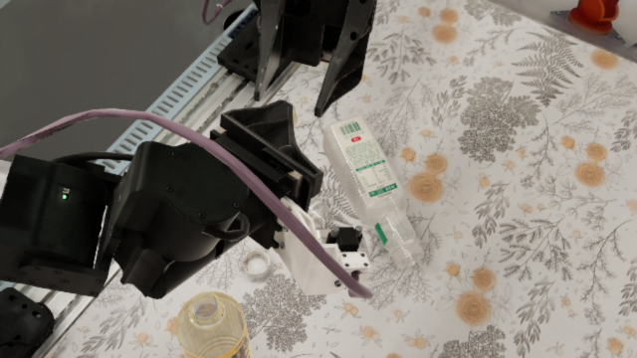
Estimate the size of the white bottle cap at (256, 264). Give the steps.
True span: about 3.6 cm
Endpoints: (256, 249), (256, 278)
Apparent span = 278 - 249 = 29 px
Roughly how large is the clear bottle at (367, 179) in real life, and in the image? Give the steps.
True span: about 20.4 cm
Endpoints: (337, 121), (413, 264)
Apparent span = sqrt((413 - 337)^2 + (264 - 121)^2) = 162 px
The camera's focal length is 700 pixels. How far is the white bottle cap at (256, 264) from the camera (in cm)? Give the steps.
Distance = focal length * true span / apparent span = 700 * 3.6 / 29 = 86.9 cm
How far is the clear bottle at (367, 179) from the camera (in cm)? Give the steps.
Distance = focal length * true span / apparent span = 700 * 20.4 / 162 = 88.1 cm
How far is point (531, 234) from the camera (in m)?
0.884
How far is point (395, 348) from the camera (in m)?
0.800
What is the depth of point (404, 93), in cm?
100.7
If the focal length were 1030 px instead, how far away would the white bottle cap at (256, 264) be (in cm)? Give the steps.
Distance = focal length * true span / apparent span = 1030 * 3.6 / 29 = 127.9 cm
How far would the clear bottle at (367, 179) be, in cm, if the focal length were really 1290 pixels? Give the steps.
Distance = focal length * true span / apparent span = 1290 * 20.4 / 162 = 162.4 cm
